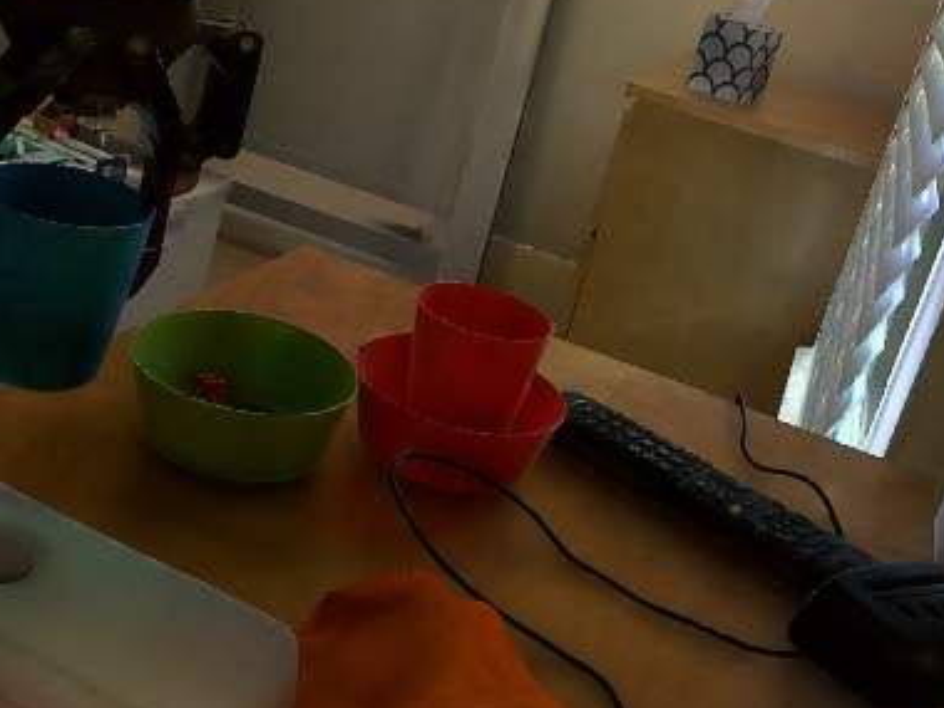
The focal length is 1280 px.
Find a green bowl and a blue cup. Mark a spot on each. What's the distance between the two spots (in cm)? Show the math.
Green bowl: at (269, 403), depth ≈ 71.3 cm
Blue cup: at (53, 229), depth ≈ 52.0 cm
Gap across the image ≈ 11.1 cm
Depth gap = 71.3 − 52.0 = 19.3 cm
Distance = √(gap across the image² + depth gap²) = √(11.1² + 19.3²) = 22.3 cm
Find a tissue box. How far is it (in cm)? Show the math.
Location: (746, 48)
Opposite edges: (705, 22), (778, 47)
Span in the image = √((778 − 705)² + (47 − 22)²) = 77 px
Real span ≈ 13.3 cm
Depth = focal length × real span / span in the image = 1280 × 13.3 / 77 = 221.1 cm
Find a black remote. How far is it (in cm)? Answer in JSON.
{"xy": [736, 512], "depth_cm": 68.3}
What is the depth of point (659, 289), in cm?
216.4
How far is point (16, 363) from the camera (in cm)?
54.8
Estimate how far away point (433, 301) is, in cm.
72.0
